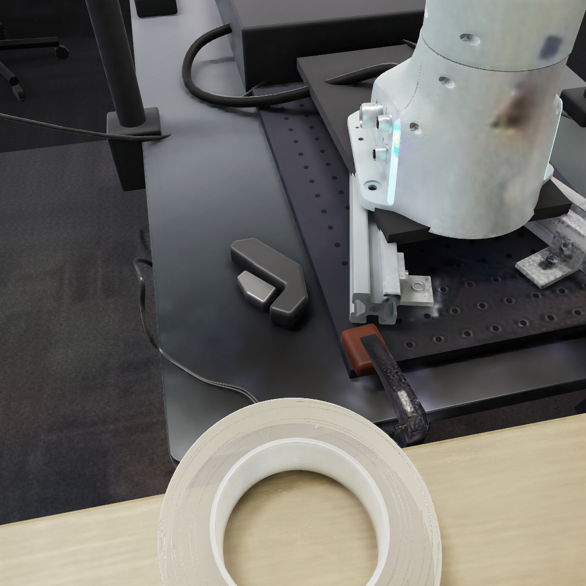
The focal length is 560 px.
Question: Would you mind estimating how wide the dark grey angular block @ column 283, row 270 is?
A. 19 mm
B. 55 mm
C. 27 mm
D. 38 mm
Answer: B

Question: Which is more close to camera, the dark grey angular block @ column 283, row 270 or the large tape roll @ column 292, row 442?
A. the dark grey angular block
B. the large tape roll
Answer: B

